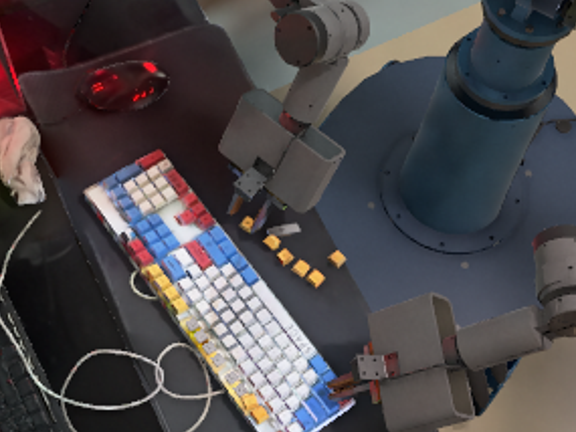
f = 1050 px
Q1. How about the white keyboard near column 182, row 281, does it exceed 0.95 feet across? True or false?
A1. False

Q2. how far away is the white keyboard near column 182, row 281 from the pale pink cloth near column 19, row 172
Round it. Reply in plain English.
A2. The distance is about 1 foot.

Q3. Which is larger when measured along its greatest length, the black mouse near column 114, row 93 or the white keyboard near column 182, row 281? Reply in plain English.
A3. That would be the white keyboard.

